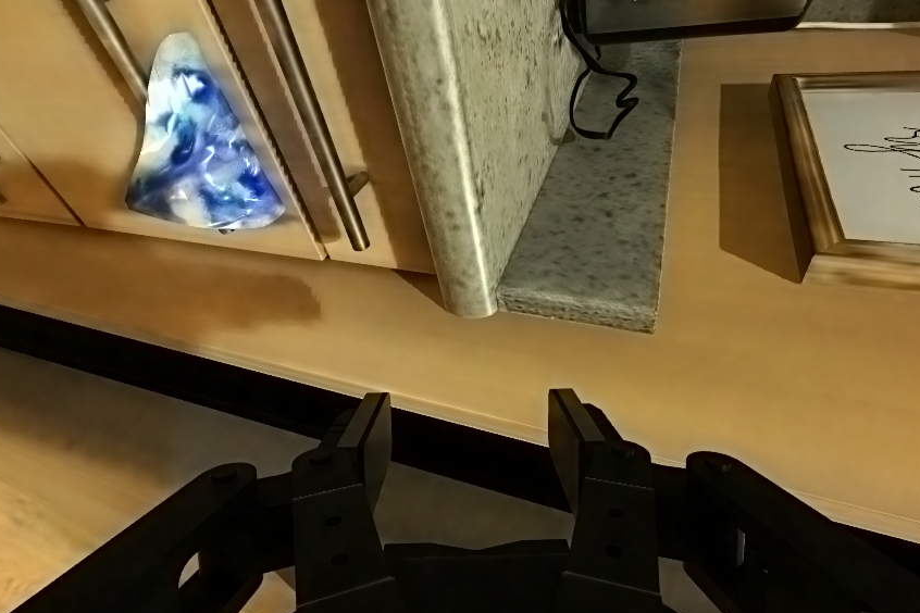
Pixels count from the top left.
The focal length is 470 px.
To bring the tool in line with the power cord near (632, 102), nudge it right.
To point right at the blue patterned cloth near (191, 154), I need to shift 17.8 cm to the left and 10.2 cm up.
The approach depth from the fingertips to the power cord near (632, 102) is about 17.3 cm.
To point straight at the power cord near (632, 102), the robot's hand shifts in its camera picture up.
